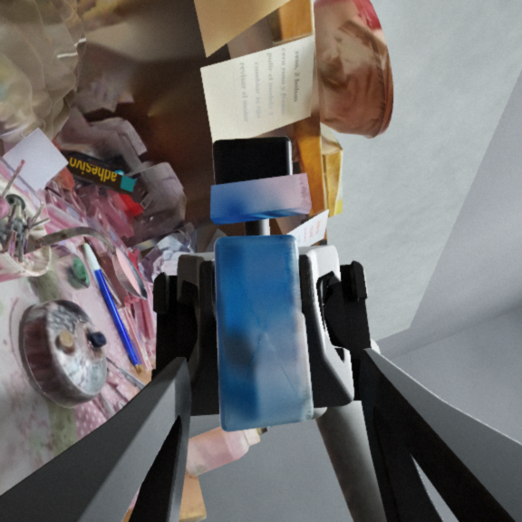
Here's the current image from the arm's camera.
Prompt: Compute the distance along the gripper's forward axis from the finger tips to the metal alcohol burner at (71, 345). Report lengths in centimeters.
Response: approx. 17.0 centimeters

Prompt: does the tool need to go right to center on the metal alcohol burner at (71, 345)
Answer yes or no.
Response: no

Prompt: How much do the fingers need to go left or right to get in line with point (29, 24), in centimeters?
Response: left 17.1 centimeters

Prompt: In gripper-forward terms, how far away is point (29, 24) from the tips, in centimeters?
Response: approx. 27.9 centimeters

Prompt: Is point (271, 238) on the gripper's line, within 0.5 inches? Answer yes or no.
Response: no

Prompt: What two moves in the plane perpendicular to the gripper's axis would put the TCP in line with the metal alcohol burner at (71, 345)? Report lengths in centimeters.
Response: left 14.5 centimeters, down 12.6 centimeters

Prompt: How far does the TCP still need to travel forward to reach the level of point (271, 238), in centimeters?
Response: approx. 1.6 centimeters

